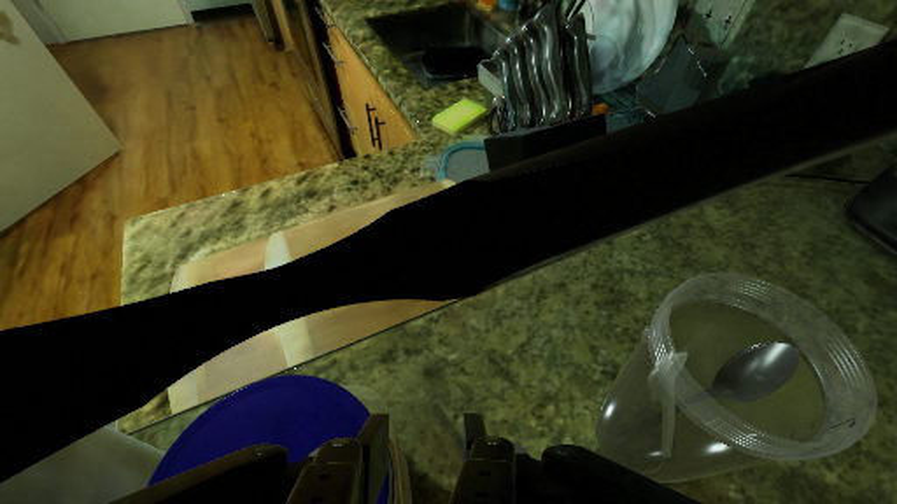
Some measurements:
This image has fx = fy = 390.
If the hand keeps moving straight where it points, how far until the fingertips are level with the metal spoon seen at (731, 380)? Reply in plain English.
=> The fingertips would come level with the metal spoon seen at (731, 380) after a forward move of 95 millimetres.
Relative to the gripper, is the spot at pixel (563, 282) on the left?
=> no
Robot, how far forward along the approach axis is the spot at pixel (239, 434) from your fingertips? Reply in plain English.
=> Along the gripper's pointing direction, the spot at pixel (239, 434) lies ahead of the fingertips by 44 millimetres.
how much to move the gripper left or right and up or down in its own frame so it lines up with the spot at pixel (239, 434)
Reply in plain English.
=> To line the gripper up with the spot at pixel (239, 434) in its own frame, it should move 96 millimetres left and 13 millimetres down.
